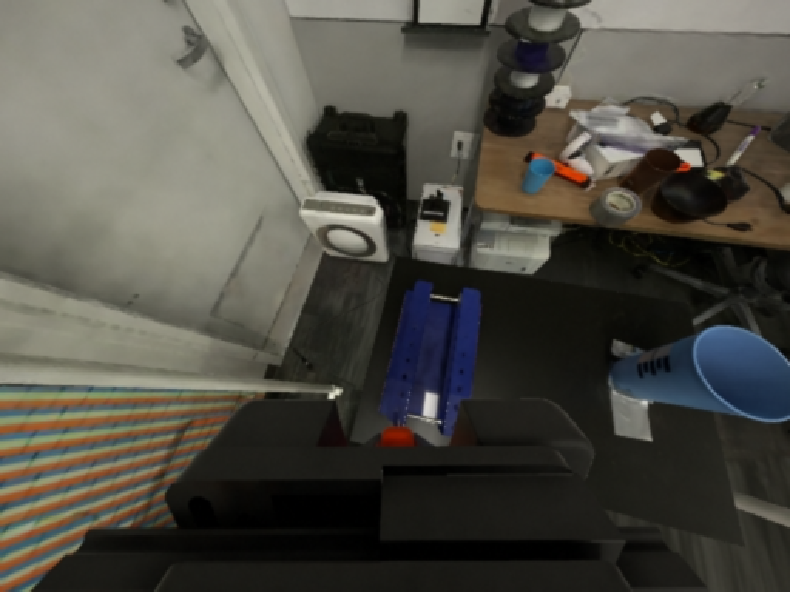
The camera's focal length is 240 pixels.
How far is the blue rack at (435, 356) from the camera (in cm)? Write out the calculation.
Real span: about 12.1 cm
Opposite edges: (393, 347), (475, 365)
Span in the image = sqrt((475 - 393)^2 + (365 - 347)^2) = 84 px
Distance from the camera = focal length * real span / span in the image = 240 * 12.1 / 84 = 34.6 cm
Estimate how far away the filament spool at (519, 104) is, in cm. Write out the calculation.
Real span: about 19.4 cm
Opposite edges: (489, 100), (544, 108)
Span in the image = sqrt((544 - 489)^2 + (108 - 100)^2) = 56 px
Distance from the camera = focal length * real span / span in the image = 240 * 19.4 / 56 = 83.1 cm
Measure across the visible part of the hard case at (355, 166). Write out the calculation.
Real span: about 52.4 cm
Opposite edges: (313, 166), (407, 167)
Span in the image = sqrt((407 - 313)^2 + (167 - 166)^2) = 94 px
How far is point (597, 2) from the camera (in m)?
0.765
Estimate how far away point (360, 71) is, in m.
1.079
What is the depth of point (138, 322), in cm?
63.5
